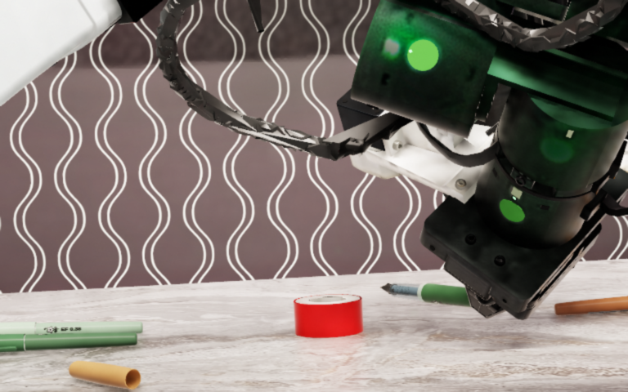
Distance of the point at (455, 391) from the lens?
About 33.4 inches.
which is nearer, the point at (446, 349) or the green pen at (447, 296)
The green pen at (447, 296).
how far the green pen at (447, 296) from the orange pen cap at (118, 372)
About 8.3 inches.
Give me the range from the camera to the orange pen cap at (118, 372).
About 35.4 inches.
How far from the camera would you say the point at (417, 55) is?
About 25.9 inches.
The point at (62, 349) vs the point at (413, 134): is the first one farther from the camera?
Yep.
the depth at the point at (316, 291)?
About 50.3 inches.
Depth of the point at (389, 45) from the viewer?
About 25.9 inches.
